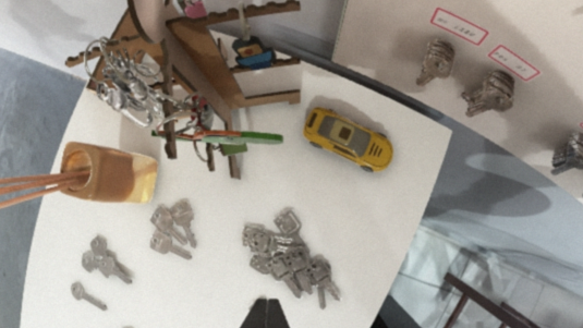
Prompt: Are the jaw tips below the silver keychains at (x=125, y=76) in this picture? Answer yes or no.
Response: yes

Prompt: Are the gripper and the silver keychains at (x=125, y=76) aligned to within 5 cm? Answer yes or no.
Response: no

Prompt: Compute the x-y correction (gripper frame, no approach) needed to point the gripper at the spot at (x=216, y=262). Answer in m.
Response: left 0.062 m and down 0.106 m

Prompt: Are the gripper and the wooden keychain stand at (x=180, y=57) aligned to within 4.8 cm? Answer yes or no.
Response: no

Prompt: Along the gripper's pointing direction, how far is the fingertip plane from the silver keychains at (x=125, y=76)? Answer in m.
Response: approx. 0.084 m

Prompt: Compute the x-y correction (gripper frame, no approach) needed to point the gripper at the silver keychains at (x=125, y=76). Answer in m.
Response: left 0.084 m and up 0.077 m

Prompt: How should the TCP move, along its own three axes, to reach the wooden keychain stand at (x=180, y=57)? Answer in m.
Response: left 0.049 m, up 0.084 m and forward 0.085 m

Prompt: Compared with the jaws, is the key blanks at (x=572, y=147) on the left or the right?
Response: right

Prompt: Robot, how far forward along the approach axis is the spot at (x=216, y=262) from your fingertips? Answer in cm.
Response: approx. 12.8 cm

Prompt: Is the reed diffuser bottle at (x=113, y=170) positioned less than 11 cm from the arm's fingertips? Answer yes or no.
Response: no

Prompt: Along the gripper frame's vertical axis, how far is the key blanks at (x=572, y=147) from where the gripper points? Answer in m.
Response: up 0.042 m

